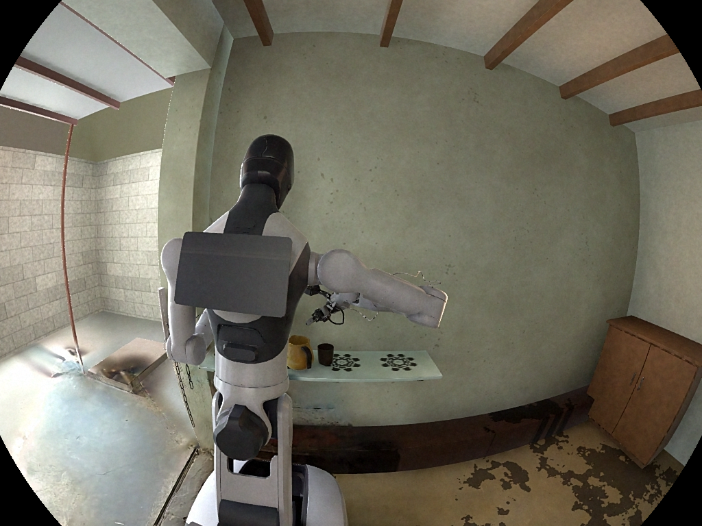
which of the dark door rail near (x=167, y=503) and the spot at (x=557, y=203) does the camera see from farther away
The spot at (x=557, y=203)
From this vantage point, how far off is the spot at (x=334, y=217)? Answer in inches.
46.7 inches
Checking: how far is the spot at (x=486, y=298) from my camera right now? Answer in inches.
50.5 inches
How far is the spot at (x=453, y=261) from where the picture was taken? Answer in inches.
48.9 inches
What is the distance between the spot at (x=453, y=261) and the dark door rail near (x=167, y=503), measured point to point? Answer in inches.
77.7 inches
